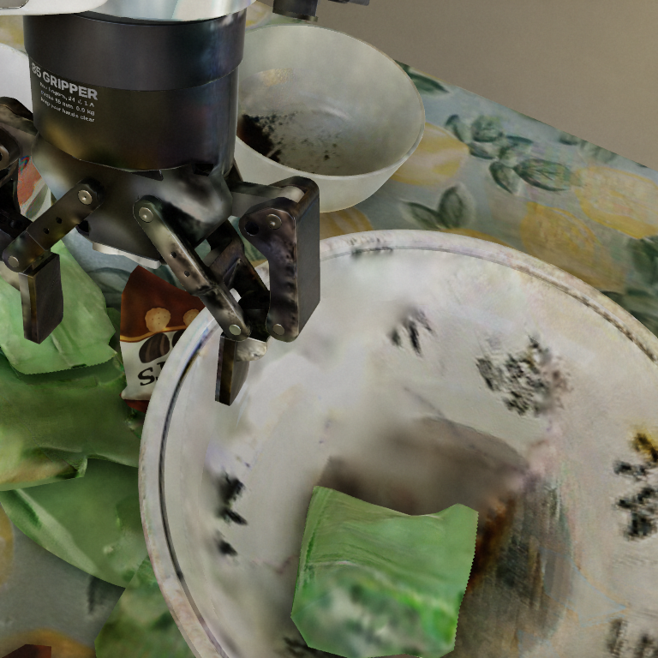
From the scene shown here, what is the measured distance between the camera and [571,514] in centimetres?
59.5

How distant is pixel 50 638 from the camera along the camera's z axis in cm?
50.2

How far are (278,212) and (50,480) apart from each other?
0.740 feet

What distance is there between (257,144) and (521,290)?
221 mm

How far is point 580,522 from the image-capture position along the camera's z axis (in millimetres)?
592

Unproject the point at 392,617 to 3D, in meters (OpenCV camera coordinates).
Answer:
(0.031, 0.141, 0.500)

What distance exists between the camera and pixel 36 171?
1.955 ft

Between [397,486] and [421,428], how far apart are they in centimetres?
4.2

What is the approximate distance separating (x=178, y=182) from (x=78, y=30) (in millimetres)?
71

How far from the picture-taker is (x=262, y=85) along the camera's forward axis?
2.393 ft

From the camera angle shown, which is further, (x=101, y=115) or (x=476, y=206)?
(x=476, y=206)

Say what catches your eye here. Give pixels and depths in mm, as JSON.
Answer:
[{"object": "green packet", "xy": [346, 557], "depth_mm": 508}]

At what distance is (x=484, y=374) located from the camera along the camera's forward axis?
2.074 feet

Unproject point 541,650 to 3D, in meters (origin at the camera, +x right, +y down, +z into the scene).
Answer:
(0.113, 0.170, 0.541)

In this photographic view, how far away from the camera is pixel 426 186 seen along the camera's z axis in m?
0.742

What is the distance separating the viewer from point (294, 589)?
531mm

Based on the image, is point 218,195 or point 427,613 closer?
point 218,195
